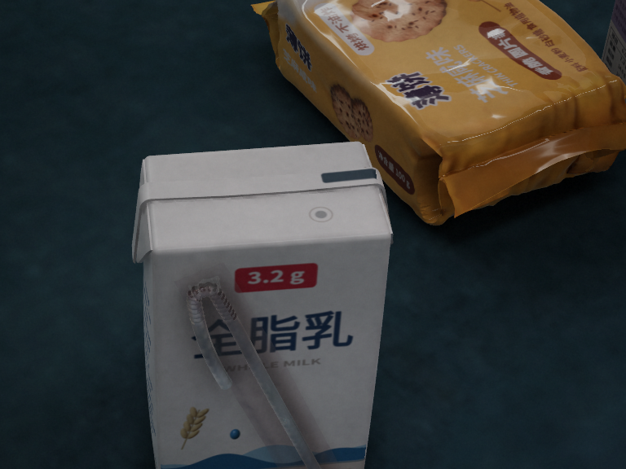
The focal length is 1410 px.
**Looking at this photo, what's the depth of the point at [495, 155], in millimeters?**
514

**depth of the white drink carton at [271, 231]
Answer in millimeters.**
370

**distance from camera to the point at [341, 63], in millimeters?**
544

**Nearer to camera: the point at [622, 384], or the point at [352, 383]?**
point at [352, 383]

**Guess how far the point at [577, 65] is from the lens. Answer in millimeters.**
537

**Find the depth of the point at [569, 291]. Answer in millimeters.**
515

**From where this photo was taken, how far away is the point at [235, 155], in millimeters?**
393

